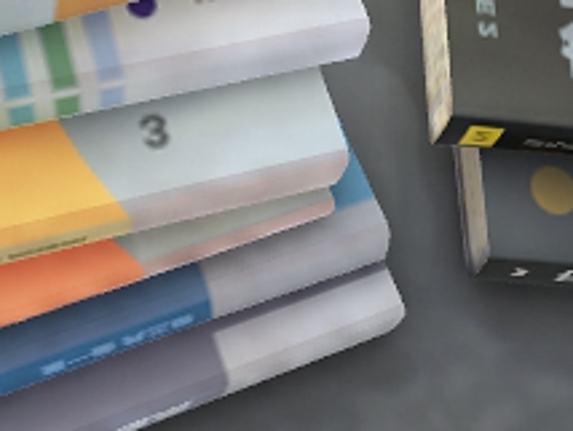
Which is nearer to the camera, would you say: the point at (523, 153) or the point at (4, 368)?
point at (4, 368)
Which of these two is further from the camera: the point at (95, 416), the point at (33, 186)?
point at (95, 416)
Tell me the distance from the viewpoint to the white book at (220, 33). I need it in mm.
240
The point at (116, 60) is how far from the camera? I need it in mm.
231
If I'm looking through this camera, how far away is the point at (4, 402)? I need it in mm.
265
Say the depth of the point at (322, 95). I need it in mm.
261
